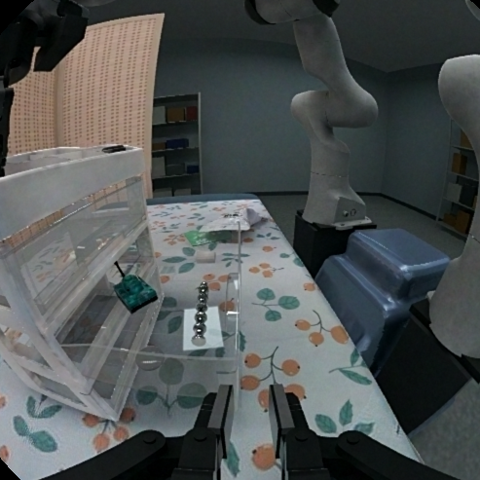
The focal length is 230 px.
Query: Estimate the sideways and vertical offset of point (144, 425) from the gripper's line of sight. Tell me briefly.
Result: Correction is 3.9 in left and 3.3 in down.
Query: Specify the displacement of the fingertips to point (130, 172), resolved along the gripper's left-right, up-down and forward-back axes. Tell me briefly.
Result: It needs 4.9 in left, 6.3 in up and 4.1 in forward.
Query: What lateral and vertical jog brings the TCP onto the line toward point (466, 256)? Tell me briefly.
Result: Move the gripper 10.9 in right and 2.8 in up.
